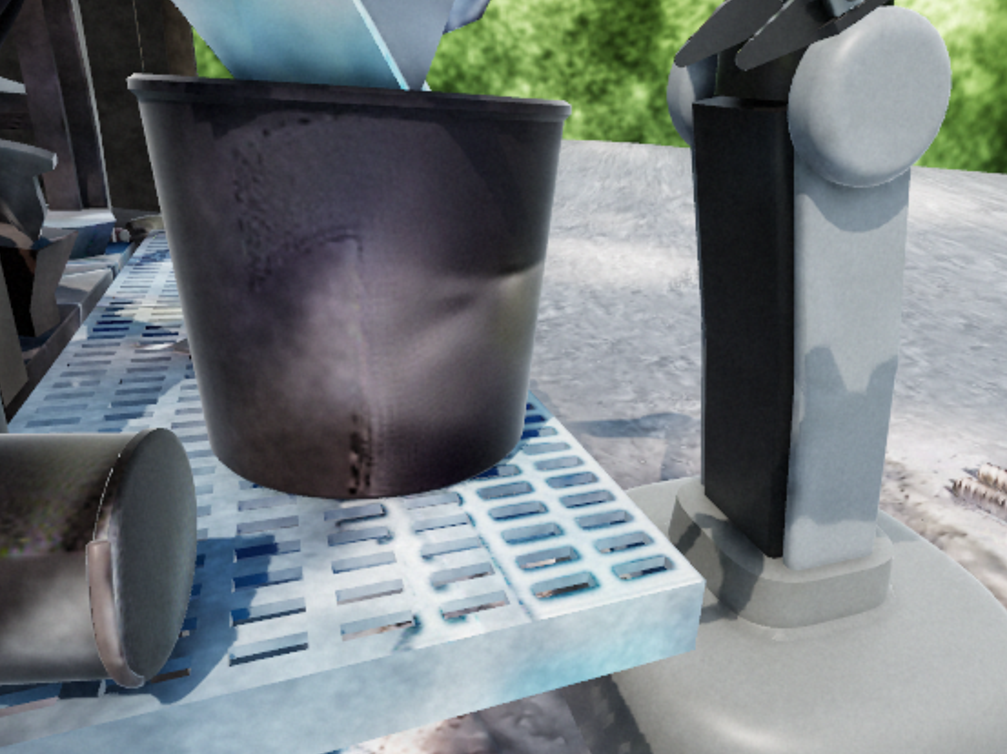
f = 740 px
Measured across, the dark metal bucket at pixel (417, 226) comes to 16.3 cm.
Looking through the camera, the dark metal bucket at pixel (417, 226) is about 29.8 cm away.
